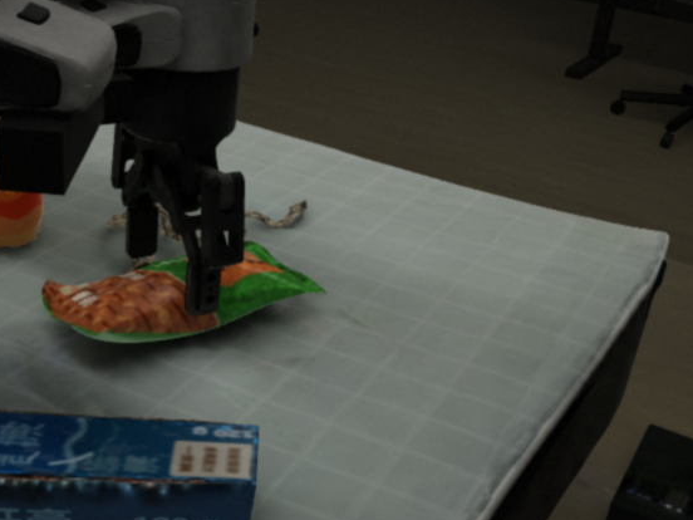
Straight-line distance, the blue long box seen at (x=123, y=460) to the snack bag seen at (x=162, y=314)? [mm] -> around 176 mm
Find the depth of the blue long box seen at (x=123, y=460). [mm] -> around 481 mm
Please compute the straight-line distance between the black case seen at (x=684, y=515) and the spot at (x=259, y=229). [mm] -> around 1110 mm
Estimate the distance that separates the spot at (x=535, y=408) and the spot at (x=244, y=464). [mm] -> around 241 mm
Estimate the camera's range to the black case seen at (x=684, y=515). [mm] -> around 1652 mm
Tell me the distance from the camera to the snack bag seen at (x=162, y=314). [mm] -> around 645 mm
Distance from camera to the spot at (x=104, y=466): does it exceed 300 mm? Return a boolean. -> true
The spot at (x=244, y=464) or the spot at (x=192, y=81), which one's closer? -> the spot at (x=244, y=464)
